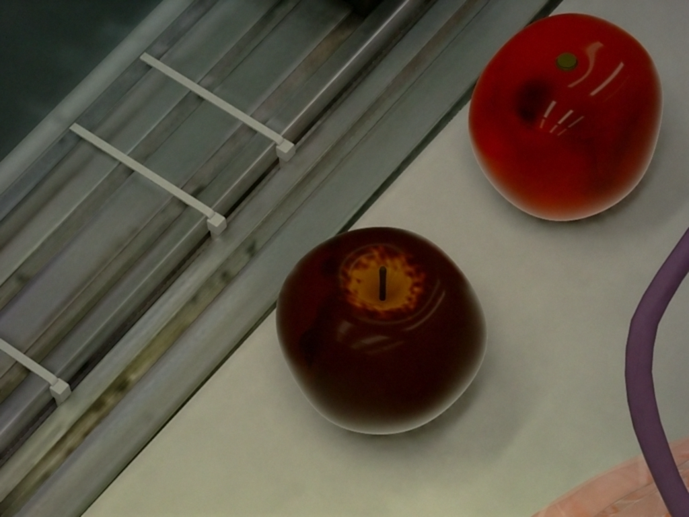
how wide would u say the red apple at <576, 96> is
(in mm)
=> The real width of the red apple at <576, 96> is roughly 77 mm.
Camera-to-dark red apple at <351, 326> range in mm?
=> Along the camera's viewing axis, the dark red apple at <351, 326> is 904 mm out.
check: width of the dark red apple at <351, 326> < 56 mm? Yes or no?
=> no
